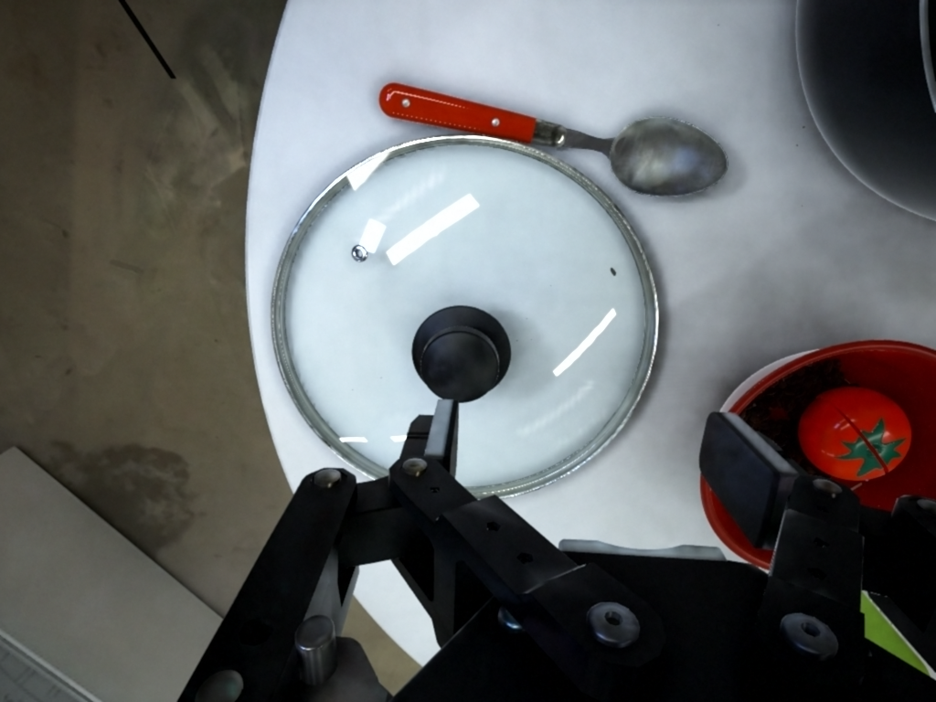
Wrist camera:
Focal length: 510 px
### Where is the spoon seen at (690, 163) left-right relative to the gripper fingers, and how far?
right: 8.2 centimetres

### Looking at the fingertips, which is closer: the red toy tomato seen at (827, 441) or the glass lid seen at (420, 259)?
the glass lid

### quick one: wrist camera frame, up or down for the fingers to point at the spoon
up

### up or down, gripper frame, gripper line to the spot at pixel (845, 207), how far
up: 5.5 centimetres

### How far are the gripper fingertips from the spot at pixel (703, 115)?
21.8 centimetres

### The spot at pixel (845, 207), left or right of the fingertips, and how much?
right: 18.0 centimetres

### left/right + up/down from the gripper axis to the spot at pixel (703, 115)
right: 9.0 centimetres, then up: 10.4 centimetres

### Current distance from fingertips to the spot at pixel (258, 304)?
24.8 centimetres

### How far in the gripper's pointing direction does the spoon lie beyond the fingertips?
15.7 centimetres

